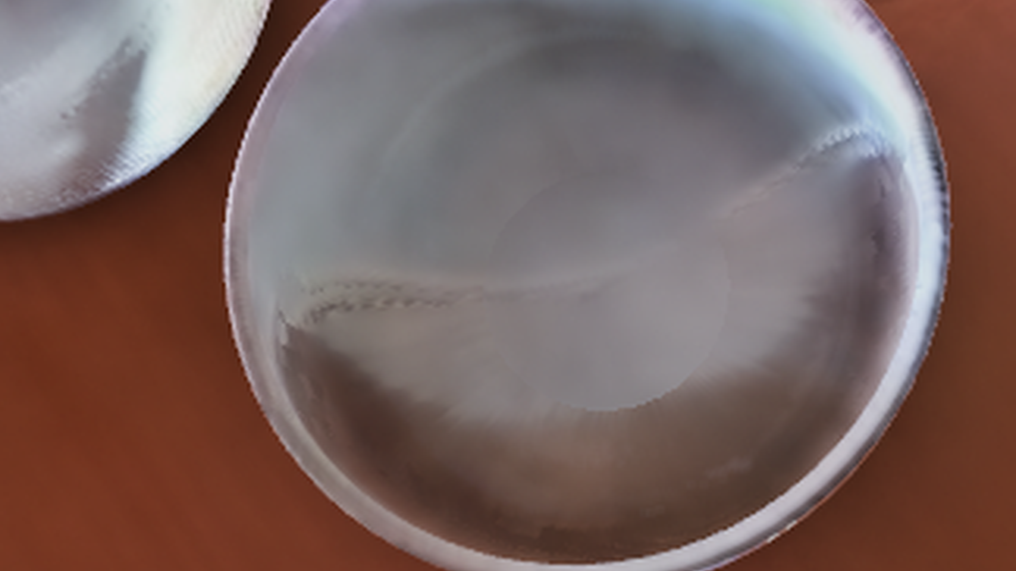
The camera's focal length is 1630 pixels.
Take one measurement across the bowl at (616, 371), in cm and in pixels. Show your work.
True span ≈ 11.3 cm
Opposite edges: (226, 240), (949, 240)
Span in pixels = 949 − 226 = 723 px
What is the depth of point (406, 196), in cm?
30.5
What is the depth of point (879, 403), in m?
0.24
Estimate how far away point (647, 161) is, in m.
0.30
